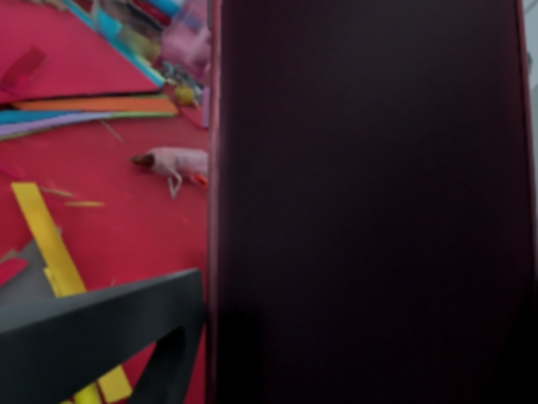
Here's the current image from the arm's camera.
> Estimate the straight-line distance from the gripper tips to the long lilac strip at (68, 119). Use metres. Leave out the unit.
0.321
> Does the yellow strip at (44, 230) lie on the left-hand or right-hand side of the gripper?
left
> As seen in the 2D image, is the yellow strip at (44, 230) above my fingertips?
yes
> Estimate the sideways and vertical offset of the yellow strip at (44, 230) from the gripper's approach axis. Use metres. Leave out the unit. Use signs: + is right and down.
(-0.169, 0.029)
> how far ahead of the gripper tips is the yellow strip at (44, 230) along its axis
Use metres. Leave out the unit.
0.119
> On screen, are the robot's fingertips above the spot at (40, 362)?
yes
